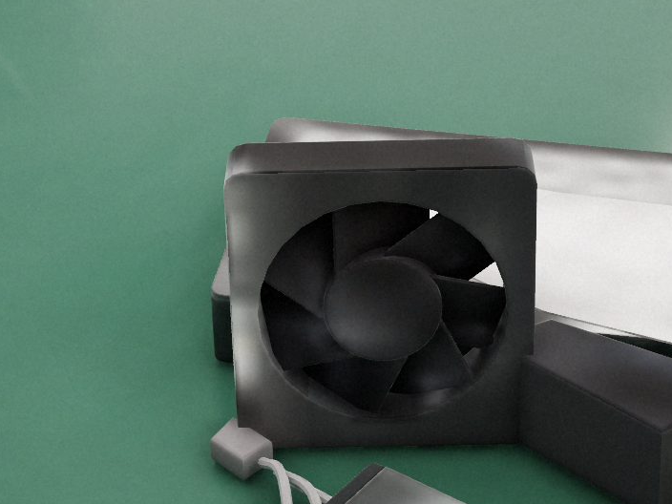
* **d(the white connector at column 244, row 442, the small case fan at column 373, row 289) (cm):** 4.2
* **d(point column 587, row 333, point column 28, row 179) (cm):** 18.5
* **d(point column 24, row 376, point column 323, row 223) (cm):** 8.7
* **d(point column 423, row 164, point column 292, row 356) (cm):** 5.1
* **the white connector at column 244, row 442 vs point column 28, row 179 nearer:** white connector at column 244, row 442
